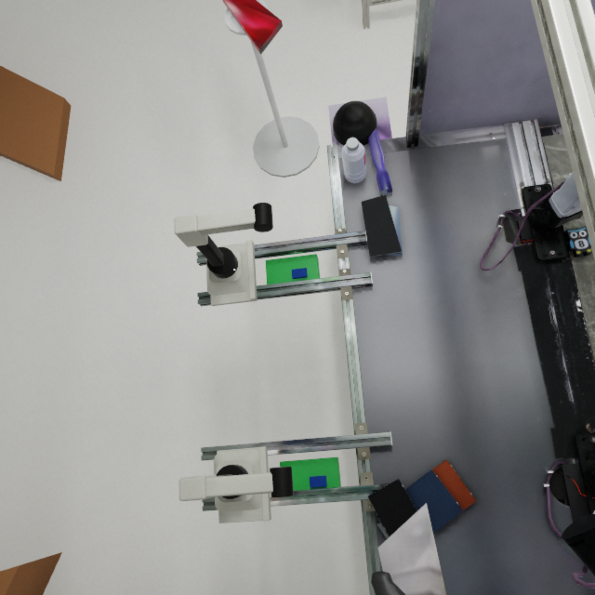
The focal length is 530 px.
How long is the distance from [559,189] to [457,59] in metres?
0.359

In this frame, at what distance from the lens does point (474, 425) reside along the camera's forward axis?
1236 millimetres

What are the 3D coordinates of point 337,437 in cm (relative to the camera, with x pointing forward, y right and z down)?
(124.5, 9.2, 32.6)

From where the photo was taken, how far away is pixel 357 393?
1306 millimetres

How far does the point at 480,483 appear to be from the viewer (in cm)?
120.1

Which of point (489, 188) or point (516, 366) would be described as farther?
point (489, 188)

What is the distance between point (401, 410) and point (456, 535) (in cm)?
29.3

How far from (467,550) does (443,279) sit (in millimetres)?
623

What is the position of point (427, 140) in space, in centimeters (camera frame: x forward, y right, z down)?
(145.0, 35.2, -42.5)

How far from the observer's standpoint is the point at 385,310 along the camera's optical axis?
134.0 centimetres

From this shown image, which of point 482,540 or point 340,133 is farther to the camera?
point 340,133

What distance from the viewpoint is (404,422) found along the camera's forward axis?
1.260 metres

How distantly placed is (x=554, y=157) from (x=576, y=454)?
742 mm

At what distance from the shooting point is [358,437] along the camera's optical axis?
4.063 feet

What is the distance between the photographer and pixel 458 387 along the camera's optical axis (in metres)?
1.264

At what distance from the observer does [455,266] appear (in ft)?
4.412
